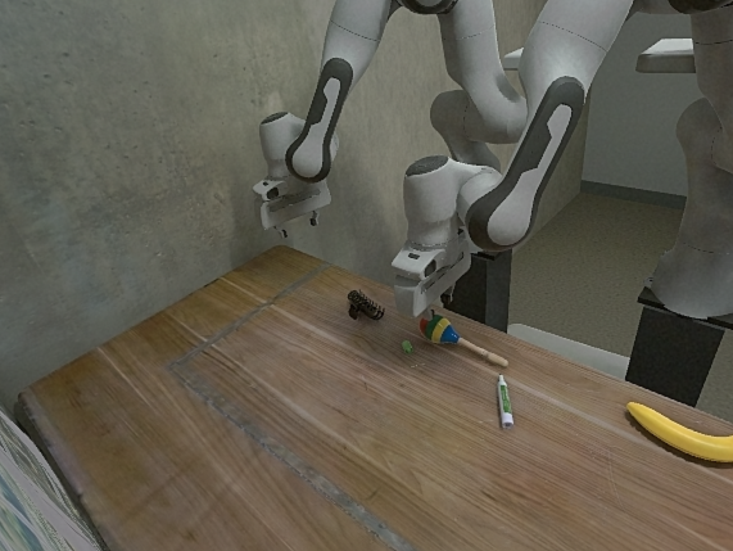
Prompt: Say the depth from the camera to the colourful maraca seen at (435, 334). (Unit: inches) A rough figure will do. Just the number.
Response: 37

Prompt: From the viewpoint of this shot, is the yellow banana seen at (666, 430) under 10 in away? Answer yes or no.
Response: No

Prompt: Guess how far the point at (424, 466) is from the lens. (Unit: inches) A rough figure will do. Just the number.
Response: 29

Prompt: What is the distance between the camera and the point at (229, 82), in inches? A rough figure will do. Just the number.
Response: 46

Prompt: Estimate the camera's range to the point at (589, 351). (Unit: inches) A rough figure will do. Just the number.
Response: 62

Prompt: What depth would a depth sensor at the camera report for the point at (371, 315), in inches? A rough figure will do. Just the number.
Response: 40

